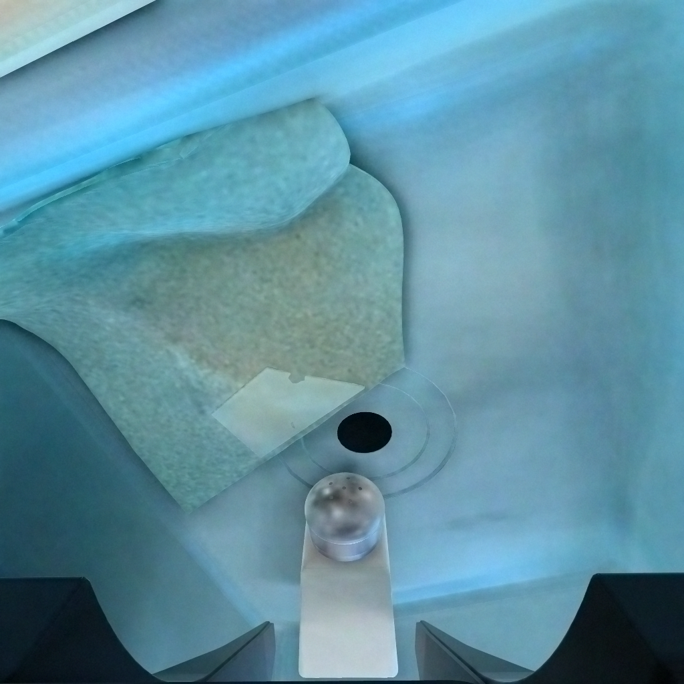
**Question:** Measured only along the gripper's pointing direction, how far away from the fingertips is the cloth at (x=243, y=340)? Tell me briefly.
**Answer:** Approx. 0.013 m.

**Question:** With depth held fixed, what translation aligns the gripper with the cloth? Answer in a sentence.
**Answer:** I'd say 0.028 m left and 0.091 m up.

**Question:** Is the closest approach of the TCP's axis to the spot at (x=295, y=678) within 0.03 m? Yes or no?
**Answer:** No

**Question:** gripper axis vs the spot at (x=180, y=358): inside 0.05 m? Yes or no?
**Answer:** No

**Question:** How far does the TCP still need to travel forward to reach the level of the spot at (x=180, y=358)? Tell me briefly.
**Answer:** 0.015 m forward.

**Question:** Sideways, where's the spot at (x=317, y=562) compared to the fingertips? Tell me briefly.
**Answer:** Roughly 0.009 m left for the spot at (x=317, y=562).

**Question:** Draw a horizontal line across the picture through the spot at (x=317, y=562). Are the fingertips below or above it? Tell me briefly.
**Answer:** The fingertips appear below the spot at (x=317, y=562) in the picture.

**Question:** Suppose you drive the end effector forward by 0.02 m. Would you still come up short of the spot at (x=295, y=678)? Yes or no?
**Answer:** Yes

